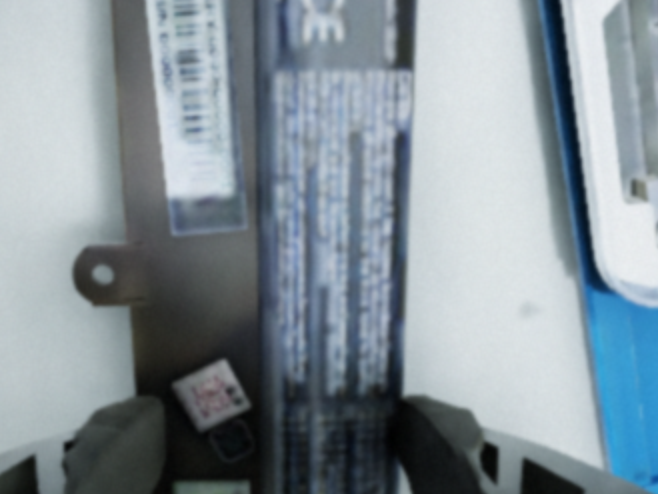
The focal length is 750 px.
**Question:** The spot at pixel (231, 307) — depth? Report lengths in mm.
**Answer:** 109 millimetres

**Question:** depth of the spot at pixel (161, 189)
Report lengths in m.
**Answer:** 0.104 metres

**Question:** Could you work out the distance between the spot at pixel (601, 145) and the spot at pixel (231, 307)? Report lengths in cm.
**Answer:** 6.5 centimetres

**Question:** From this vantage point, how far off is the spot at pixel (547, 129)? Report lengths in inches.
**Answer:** 5.4 inches

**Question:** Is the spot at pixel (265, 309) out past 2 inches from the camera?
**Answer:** yes

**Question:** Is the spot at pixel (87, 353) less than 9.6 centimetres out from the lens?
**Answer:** no

